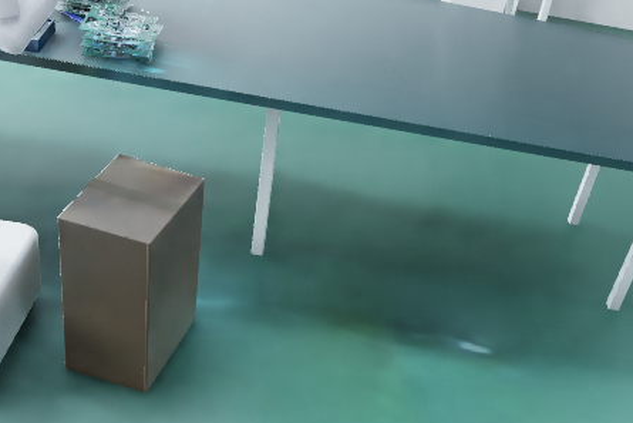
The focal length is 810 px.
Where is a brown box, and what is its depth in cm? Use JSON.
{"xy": [125, 277], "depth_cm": 198.3}
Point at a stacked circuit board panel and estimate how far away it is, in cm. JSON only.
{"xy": [108, 20], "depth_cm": 211.1}
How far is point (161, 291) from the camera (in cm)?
208.7
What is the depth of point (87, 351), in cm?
215.3
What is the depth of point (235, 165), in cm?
327.8
